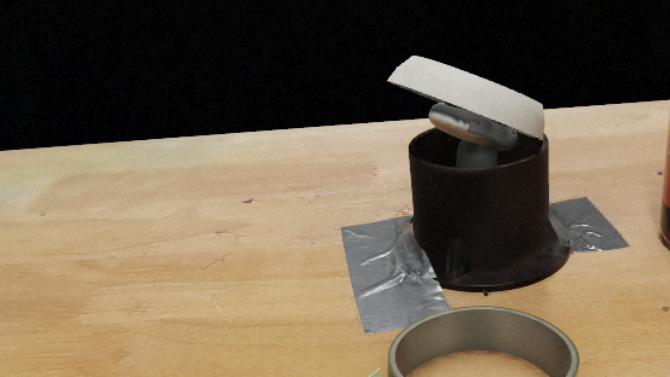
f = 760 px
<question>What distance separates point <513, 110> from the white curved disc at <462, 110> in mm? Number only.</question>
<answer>50</answer>
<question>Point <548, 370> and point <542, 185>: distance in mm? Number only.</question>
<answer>116</answer>
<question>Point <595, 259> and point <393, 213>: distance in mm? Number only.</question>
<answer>140</answer>
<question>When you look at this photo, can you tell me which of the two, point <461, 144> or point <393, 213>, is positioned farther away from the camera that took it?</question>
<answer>point <393, 213></answer>
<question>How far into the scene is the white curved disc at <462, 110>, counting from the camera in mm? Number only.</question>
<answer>417</answer>
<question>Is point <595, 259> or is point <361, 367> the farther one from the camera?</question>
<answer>point <595, 259></answer>
